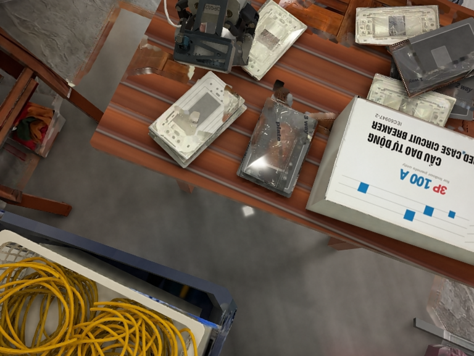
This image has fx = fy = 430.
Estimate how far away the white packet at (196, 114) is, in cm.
64.5
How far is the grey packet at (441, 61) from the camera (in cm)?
67.6
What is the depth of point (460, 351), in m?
1.076
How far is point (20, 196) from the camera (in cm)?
101.7
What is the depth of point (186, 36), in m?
0.488
